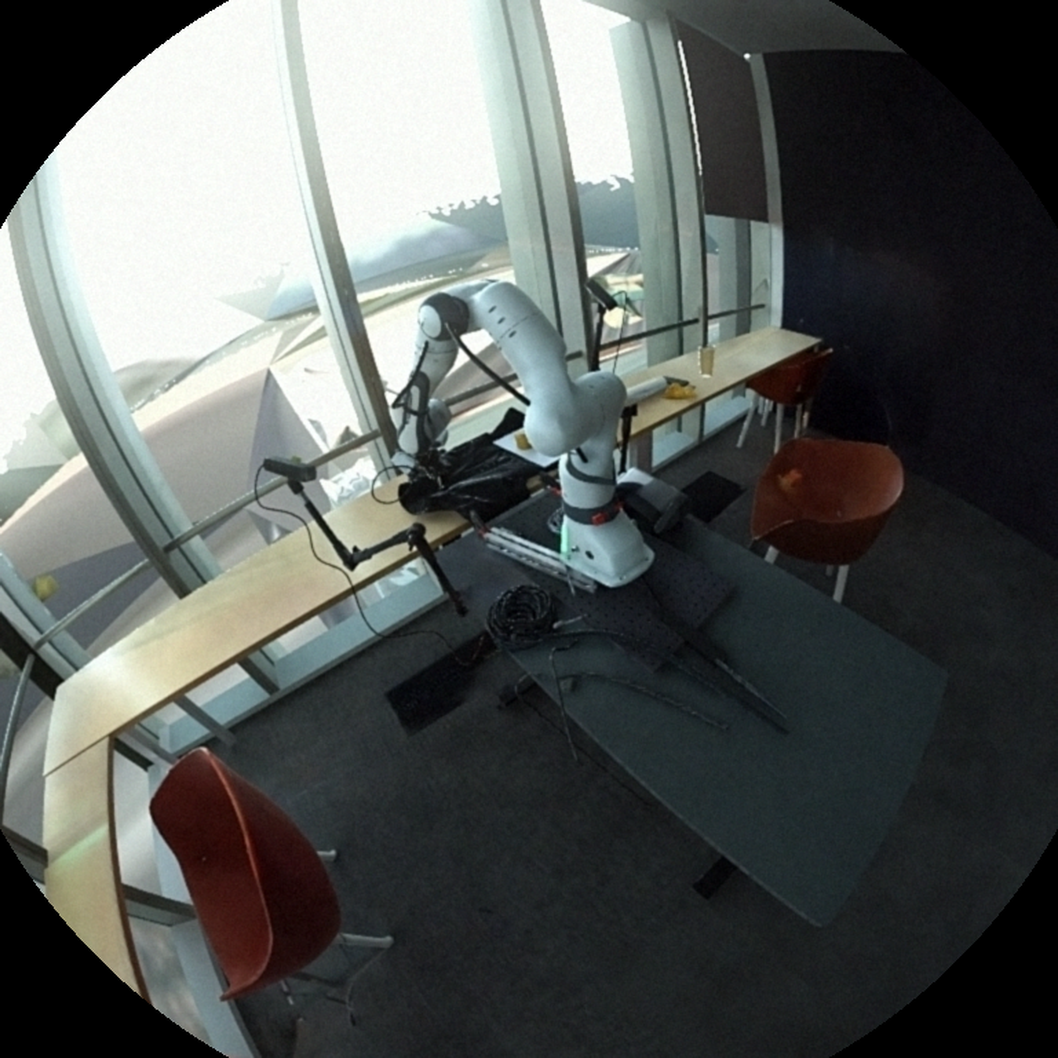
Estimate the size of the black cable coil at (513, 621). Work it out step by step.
Actual size ~ 15.4 cm
Opposite edges: (490, 633), (553, 602)
Size in the image = sqrt((553 - 490)**2 + (633 - 602)**2) = 70 px
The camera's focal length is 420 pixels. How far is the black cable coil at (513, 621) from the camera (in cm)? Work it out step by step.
Distance = focal length * actual size / size in the image = 420 * 15.4 / 70 = 92.4 cm
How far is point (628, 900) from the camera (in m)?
0.893
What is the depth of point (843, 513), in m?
1.449
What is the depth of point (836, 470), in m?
1.469
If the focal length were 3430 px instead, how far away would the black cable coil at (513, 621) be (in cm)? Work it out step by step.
Distance = focal length * actual size / size in the image = 3430 * 15.4 / 70 = 754.6 cm
